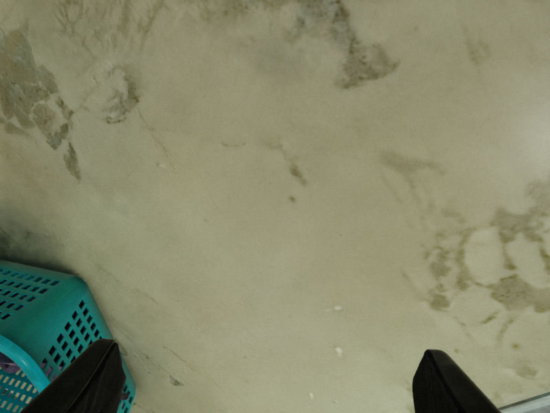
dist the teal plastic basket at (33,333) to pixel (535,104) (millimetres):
398
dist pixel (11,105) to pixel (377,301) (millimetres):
310
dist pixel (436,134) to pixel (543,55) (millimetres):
60
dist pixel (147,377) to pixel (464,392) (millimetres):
517
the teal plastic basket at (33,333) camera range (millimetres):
393
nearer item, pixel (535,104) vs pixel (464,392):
pixel (464,392)
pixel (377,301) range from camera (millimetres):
337
